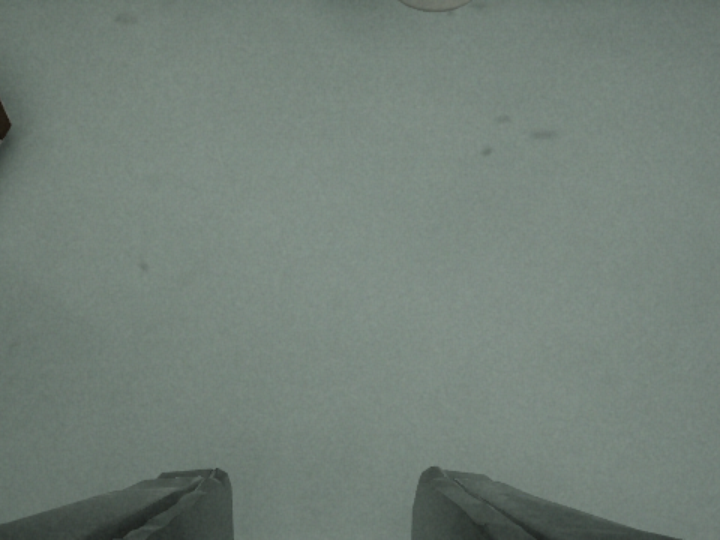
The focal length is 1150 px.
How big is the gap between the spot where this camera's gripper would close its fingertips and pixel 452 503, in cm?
2.2

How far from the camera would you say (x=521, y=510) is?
69mm

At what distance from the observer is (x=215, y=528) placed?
0.287 feet

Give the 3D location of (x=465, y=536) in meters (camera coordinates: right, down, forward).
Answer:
(0.006, 0.016, 0.069)

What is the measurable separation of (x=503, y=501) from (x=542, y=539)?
0.050ft

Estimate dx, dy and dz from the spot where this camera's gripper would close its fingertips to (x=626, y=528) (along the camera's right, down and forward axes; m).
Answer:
(0.017, -0.002, -0.034)

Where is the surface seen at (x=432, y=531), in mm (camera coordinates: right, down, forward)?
(5, 19, 86)

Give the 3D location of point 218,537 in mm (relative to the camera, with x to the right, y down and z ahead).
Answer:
(-11, 21, 89)

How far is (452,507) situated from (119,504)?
0.021 meters

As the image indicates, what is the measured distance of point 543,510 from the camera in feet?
0.226

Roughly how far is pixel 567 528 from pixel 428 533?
0.030 metres

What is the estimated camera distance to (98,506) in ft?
0.224

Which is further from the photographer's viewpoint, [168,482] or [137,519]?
[168,482]

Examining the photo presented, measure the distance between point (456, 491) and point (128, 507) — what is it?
25 millimetres

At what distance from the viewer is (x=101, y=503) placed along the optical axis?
0.071 metres

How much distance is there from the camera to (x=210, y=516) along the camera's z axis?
0.278 ft

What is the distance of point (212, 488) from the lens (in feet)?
0.285

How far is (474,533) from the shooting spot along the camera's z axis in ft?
0.214

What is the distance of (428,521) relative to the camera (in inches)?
3.48
